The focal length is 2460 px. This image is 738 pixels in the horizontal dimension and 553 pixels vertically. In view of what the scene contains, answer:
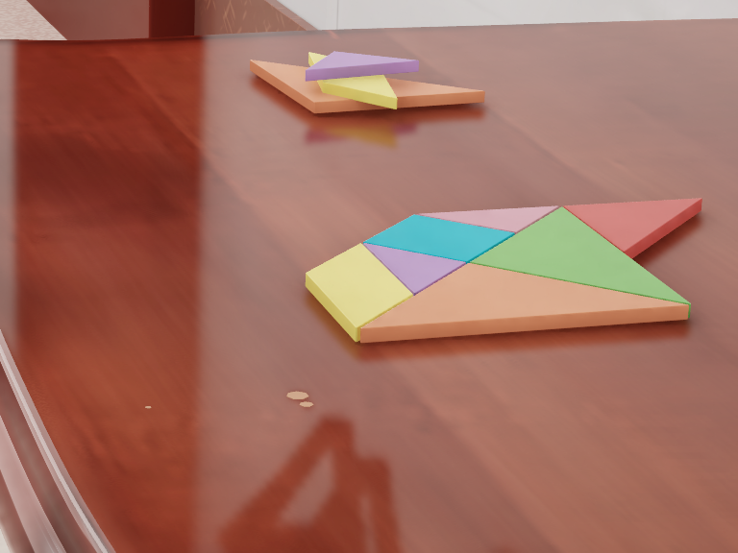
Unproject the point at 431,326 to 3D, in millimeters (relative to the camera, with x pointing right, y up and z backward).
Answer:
(19, -15, -734)

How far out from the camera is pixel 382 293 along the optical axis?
759 mm

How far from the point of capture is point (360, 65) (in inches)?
39.52

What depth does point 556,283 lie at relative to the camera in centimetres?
77.4

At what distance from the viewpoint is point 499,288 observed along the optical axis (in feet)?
2.518

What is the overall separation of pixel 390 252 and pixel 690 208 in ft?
0.408

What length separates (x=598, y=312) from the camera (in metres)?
0.750

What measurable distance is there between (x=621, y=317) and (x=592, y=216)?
99mm

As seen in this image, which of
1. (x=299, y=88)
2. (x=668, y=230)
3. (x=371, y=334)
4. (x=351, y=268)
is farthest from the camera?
(x=299, y=88)

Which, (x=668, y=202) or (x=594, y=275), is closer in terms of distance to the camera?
(x=594, y=275)

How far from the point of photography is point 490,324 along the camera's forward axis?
740 millimetres

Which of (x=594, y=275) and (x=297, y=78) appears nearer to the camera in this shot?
(x=594, y=275)

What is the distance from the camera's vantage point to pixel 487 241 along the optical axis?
2.671 feet

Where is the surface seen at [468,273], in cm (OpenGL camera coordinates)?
(3.2, 0.1, -78.1)

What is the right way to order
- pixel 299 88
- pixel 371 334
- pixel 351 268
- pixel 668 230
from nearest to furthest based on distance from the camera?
pixel 371 334, pixel 351 268, pixel 668 230, pixel 299 88

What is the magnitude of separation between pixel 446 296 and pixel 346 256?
4.8cm

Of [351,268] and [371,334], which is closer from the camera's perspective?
[371,334]

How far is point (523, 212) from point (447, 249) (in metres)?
0.053

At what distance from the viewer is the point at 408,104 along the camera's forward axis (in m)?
0.998

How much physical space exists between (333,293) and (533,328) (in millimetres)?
63

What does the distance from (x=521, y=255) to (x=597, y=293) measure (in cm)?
4.2

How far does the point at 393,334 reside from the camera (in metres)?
0.731

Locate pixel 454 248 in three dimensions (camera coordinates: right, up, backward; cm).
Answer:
(2.8, 0.9, -80.6)
